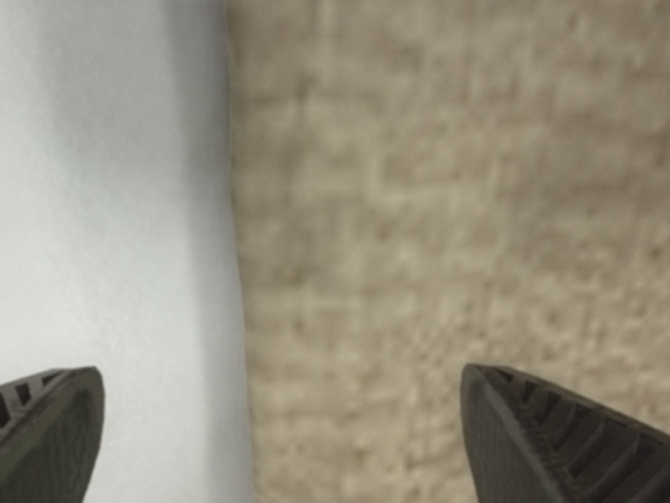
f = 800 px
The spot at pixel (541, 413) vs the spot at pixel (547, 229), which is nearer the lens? The spot at pixel (541, 413)
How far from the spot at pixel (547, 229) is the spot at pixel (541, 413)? 3 centimeters
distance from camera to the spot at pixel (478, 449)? 8 centimeters
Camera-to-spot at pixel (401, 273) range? 10 centimeters
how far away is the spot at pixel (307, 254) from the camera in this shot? 9 centimeters
